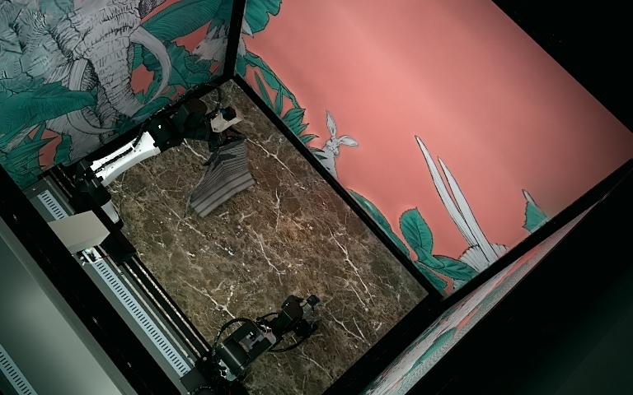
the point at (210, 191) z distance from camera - 7.7 ft
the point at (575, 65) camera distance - 4.4 ft
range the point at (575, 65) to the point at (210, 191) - 4.5 ft
